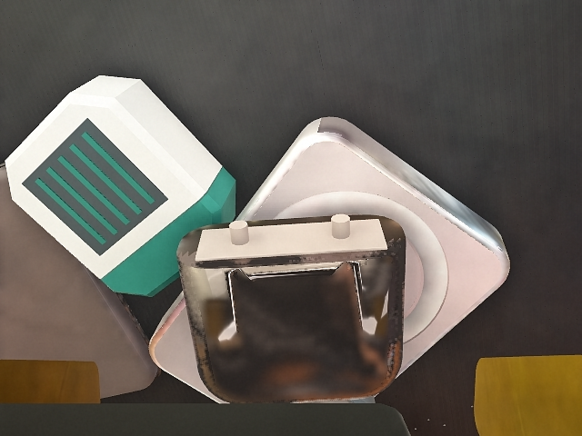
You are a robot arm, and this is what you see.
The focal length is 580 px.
The depth of the white teal block @ (106,163) is 0.14 meters.
The white teal block @ (106,163) and the surface at (199,269) are 0.04 meters apart.
Of the surface at (429,237) and the surface at (199,269), the one in front from the camera's view is the surface at (199,269).
distance from the surface at (274,226) to the surface at (207,359) is roughly 0.04 meters
The camera is separated from the surface at (274,226) by 0.14 meters.
